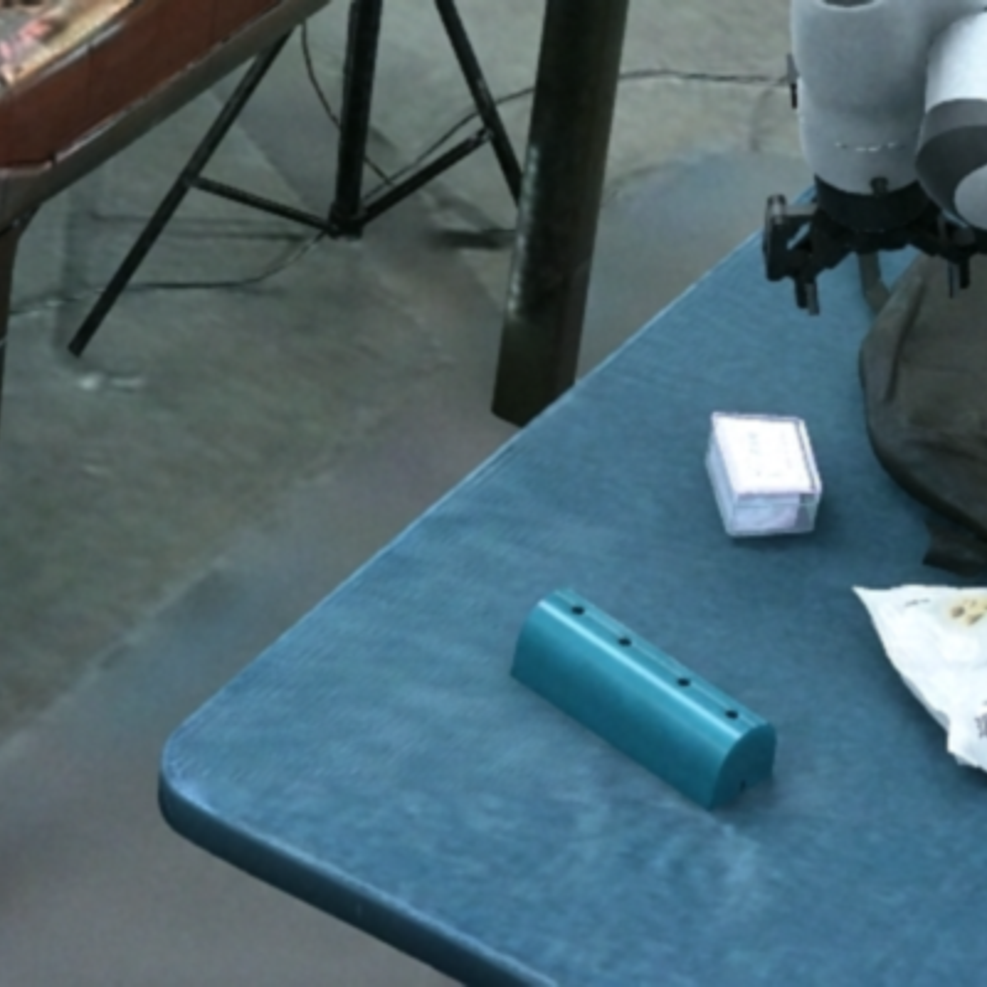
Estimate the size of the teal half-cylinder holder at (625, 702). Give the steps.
Physical size ≈ 17.9 cm
Edge pixels: (525, 621), (759, 782)
Size in the image = √((759 - 525)² + (782 - 621)²) = 284 px
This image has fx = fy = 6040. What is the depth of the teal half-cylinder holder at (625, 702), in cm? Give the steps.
Distance from the camera = focal length · physical size / size in the image = 6040 · 17.9 / 284 = 380.7 cm
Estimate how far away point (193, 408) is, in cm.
529.6
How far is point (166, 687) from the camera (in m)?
4.97
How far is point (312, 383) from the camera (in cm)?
535.2
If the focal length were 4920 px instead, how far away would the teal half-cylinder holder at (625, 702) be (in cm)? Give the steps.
Distance from the camera = focal length · physical size / size in the image = 4920 · 17.9 / 284 = 310.1 cm
